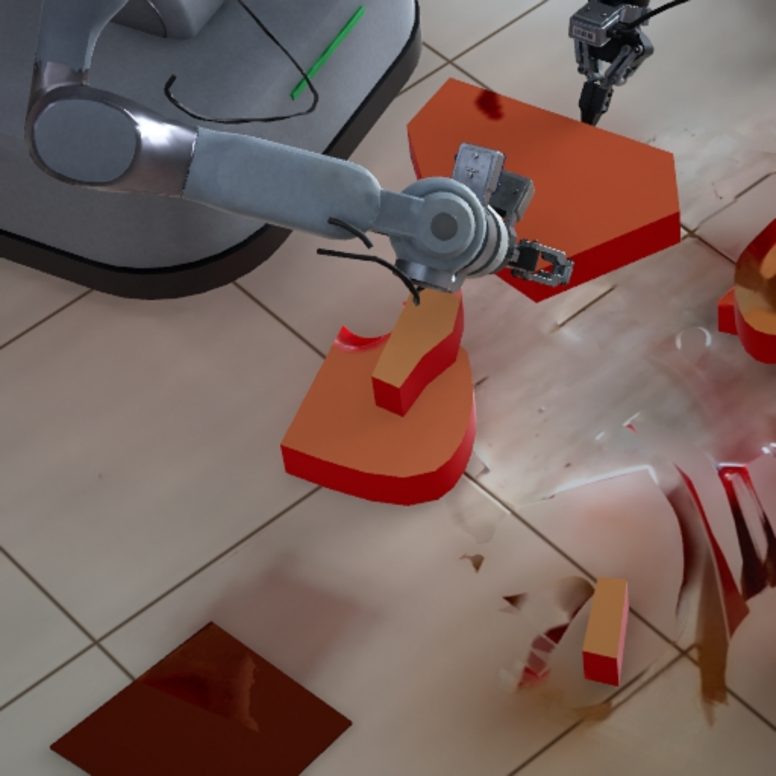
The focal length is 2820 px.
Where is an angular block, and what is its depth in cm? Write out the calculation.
Location: (399, 381)
Opposite edges: (391, 334), (452, 363)
Apparent size = sqrt((452 - 391)^2 + (363 - 334)^2) = 68 px
Actual size: about 7.5 cm
Distance = focal length * actual size / apparent size = 2820 * 7.5 / 68 = 311.0 cm
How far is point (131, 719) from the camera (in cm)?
278.3
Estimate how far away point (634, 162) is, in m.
3.055
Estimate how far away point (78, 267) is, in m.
3.104
